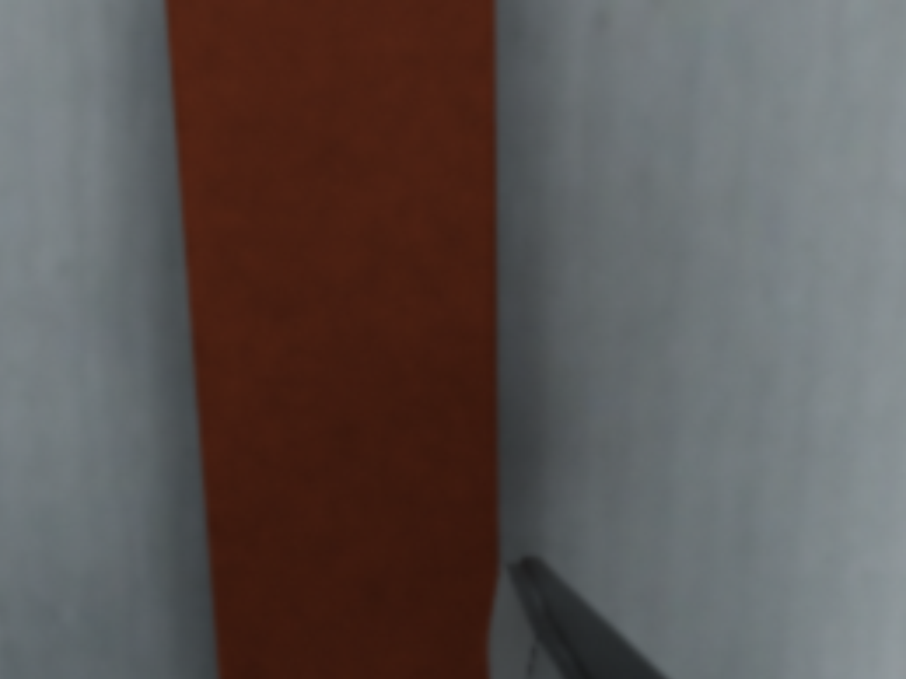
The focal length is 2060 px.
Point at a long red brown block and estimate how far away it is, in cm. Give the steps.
Pixel: (330, 19)
Opposite edges: (192, 349), (496, 342)
Apparent size = sqrt((496 - 192)^2 + (349 - 342)^2) = 304 px
True size: about 2.9 cm
Depth = focal length * true size / apparent size = 2060 * 2.9 / 304 = 19.7 cm
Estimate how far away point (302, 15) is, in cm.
18.0
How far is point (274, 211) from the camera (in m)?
0.19
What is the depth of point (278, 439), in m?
0.20
